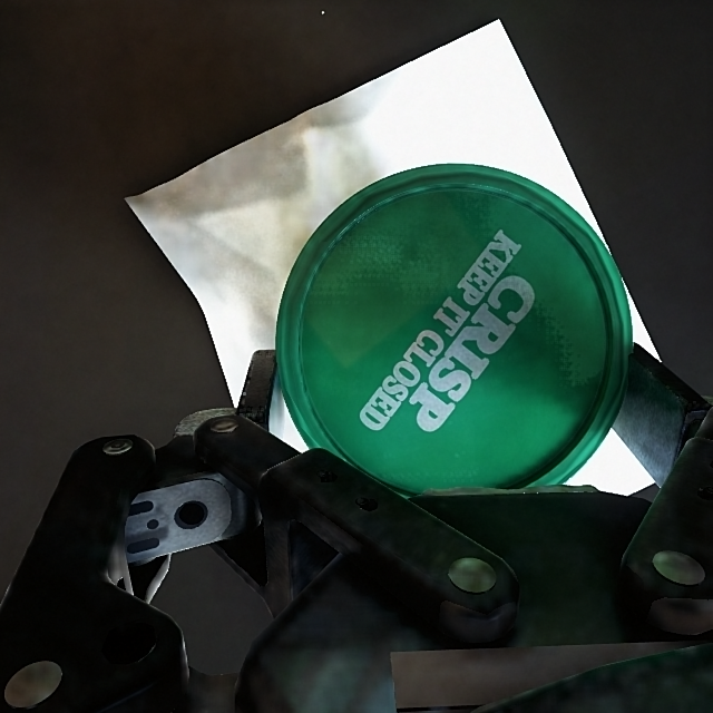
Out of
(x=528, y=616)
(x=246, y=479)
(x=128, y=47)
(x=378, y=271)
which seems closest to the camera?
(x=528, y=616)

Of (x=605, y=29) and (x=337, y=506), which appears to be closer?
(x=337, y=506)

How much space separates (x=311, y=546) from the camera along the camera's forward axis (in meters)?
0.100

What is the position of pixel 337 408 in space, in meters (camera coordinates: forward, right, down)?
(0.151, -0.005, 0.013)

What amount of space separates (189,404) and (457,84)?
0.467 feet

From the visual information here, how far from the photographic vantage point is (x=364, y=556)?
8.1 cm

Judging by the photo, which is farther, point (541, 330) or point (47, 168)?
point (47, 168)

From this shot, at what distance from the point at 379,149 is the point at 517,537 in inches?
6.05

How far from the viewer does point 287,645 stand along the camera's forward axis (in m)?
0.073

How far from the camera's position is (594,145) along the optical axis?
0.214 m

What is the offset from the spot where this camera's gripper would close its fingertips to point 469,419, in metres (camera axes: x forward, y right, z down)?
(-0.023, 0.005, 0.015)

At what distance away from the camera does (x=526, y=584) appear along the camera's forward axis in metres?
0.082

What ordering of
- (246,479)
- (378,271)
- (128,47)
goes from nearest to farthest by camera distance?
1. (246,479)
2. (378,271)
3. (128,47)

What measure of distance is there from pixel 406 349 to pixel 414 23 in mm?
127

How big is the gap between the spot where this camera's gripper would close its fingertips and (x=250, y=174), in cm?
8.7

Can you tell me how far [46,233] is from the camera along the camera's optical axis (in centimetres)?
20.8

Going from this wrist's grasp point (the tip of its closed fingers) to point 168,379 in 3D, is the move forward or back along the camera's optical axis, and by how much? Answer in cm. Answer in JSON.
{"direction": "forward", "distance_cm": 3.6}

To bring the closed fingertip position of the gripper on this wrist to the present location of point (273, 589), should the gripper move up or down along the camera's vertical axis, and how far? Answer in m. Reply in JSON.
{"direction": "down", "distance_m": 0.039}

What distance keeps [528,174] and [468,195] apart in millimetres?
73

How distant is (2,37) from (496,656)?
23.6 centimetres

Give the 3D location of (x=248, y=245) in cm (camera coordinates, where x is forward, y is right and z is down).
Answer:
(20.0, -3.5, -3.6)

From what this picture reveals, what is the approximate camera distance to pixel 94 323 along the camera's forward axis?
210 mm

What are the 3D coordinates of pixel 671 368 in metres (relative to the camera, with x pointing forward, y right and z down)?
(0.218, 0.111, 0.004)

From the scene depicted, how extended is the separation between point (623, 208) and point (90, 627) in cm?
20.7

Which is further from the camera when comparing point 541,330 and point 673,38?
point 673,38

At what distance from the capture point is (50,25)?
8.09 inches

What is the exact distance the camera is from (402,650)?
0.072 meters
